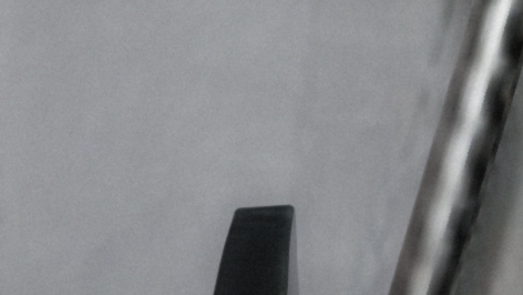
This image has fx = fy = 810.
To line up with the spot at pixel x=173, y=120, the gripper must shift left.
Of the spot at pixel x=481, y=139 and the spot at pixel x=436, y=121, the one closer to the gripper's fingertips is the spot at pixel x=481, y=139.
